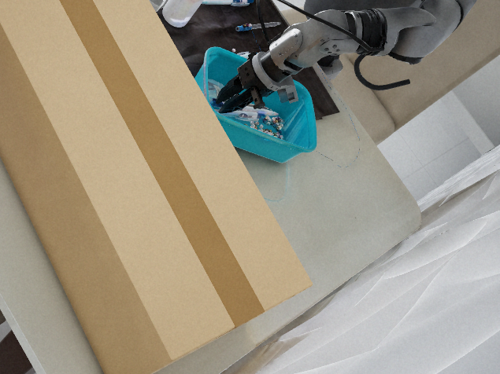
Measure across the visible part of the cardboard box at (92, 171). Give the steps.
True size ≈ 26.7 cm
Endpoints: (25, 208), (211, 107)
Size in pixels = √((211 − 25)² + (208 − 107)²) = 212 px
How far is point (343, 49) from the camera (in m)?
0.899
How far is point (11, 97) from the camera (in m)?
0.751
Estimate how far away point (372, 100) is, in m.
1.891
